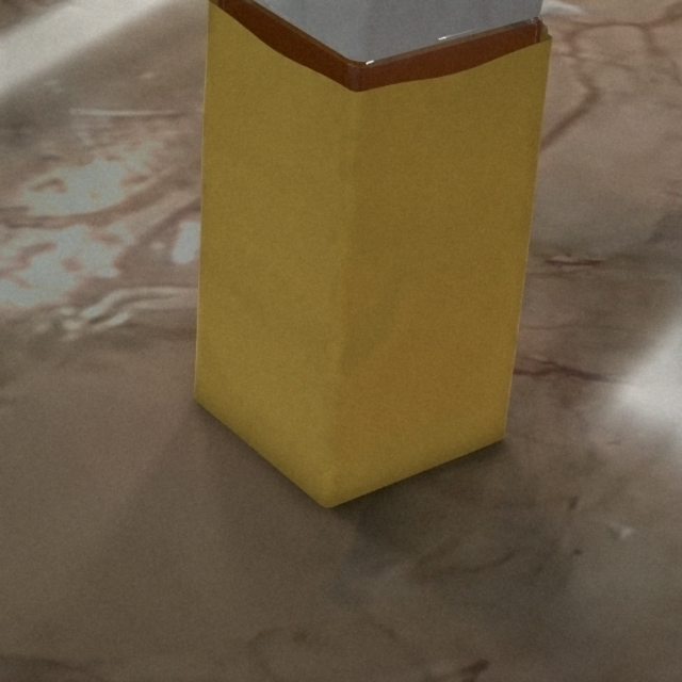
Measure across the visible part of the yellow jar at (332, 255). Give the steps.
Real span ≈ 7.5 cm
Endpoints: (199, 249), (526, 266)
Span in pixels = √((526 − 199)² + (266 − 249)²) = 327 px
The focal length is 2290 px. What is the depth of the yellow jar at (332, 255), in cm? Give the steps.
Depth = focal length × real span / span in pixels = 2290 × 7.5 / 327 = 52.5 cm
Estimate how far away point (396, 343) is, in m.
0.505
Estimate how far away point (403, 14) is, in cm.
46.1
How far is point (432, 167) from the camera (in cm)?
48.6
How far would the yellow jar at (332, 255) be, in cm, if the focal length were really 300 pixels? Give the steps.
Depth = focal length × real span / span in pixels = 300 × 7.5 / 327 = 6.9 cm
